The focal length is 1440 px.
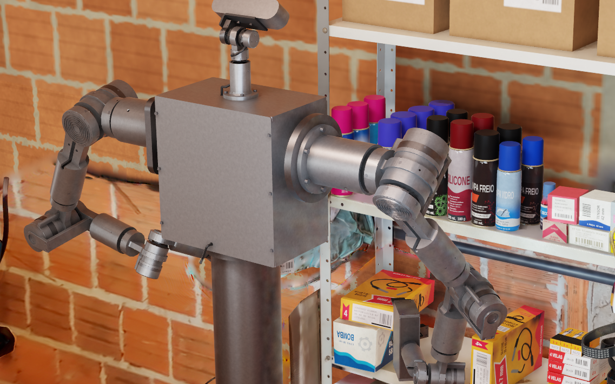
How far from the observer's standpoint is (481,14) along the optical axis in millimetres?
2947

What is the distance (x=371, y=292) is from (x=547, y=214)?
1.656 feet

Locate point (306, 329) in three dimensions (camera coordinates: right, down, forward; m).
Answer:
(-0.003, 0.317, 3.334)

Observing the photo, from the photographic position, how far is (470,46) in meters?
2.927

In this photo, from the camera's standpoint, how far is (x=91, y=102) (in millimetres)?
2935

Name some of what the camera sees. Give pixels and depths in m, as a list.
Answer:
- large yellow box (523, 341): 3.214 m

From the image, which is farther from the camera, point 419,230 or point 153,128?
point 153,128

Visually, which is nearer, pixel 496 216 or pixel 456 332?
pixel 456 332

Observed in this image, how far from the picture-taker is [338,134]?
2.690 m

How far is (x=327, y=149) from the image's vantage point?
102.56 inches

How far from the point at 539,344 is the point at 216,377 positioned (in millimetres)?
803

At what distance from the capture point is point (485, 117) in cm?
305.7

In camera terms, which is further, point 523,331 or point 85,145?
point 523,331

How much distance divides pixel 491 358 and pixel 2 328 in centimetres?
198.8

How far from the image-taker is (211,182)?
8.928ft

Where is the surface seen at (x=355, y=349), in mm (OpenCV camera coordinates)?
(109, 359, 3281)

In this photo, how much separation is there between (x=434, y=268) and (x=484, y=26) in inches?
23.35

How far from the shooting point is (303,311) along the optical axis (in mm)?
3311
